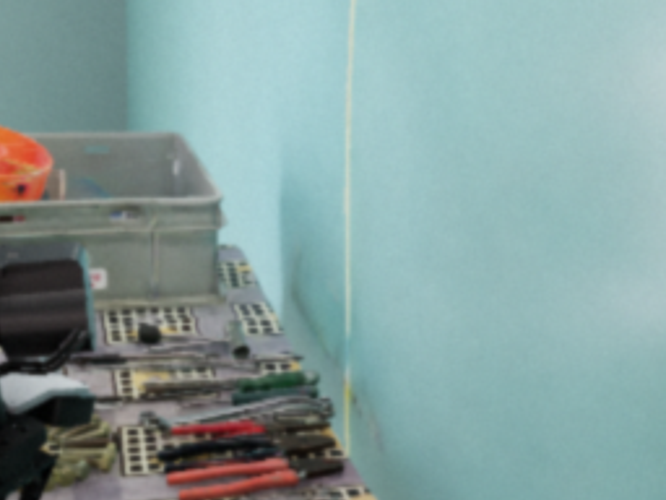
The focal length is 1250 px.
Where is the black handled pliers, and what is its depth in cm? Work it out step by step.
Pixel: (305, 444)
Endpoints: (156, 460), (335, 437)
Apparent span = sqrt((335 - 156)**2 + (460 - 437)**2) = 180 px
Real span ~ 21.2 cm
Distance = focal length * real span / apparent span = 1250 * 21.2 / 180 = 147.2 cm
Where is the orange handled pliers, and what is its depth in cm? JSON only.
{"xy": [277, 477], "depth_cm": 135.8}
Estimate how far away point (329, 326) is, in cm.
183.0
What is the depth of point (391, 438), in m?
1.57
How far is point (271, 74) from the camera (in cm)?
208.9
